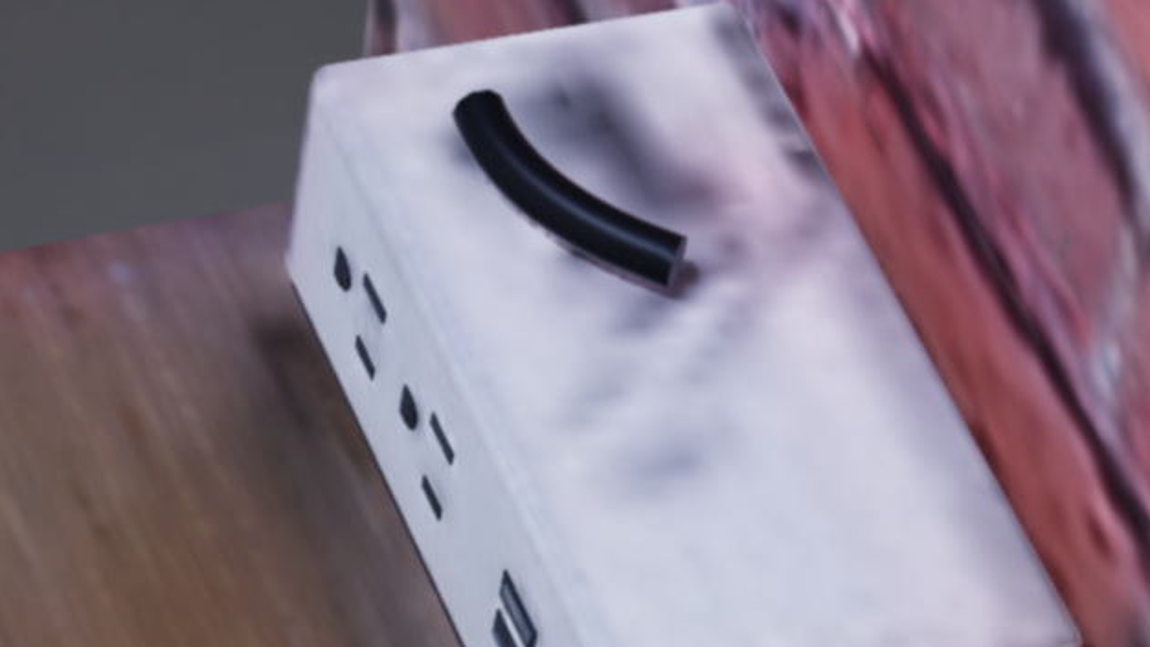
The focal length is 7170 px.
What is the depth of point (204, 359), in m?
1.111
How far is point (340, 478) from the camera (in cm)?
109.7
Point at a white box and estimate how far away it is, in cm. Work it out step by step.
Location: (662, 261)
Edges: (422, 566), (916, 334)
Apparent span = sqrt((916 - 422)**2 + (566 - 334)**2) = 546 px
Physical span ~ 8.2 cm
Depth = focal length * physical span / apparent span = 7170 * 8.2 / 546 = 107.7 cm
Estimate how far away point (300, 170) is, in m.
1.104
